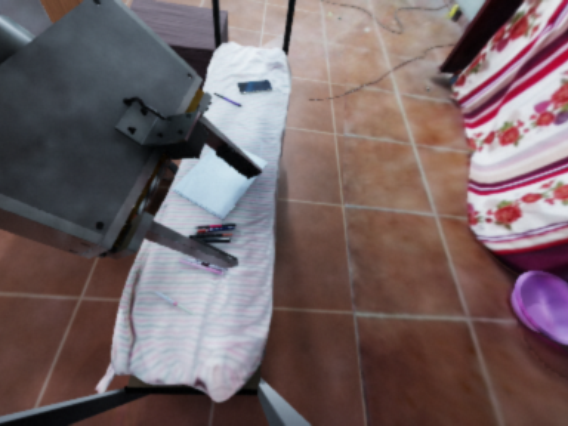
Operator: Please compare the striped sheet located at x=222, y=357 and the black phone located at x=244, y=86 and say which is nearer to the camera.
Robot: The striped sheet.
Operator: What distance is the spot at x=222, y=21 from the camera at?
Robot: 5.2 ft.
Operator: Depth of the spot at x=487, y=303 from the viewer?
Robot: 4.5 ft.
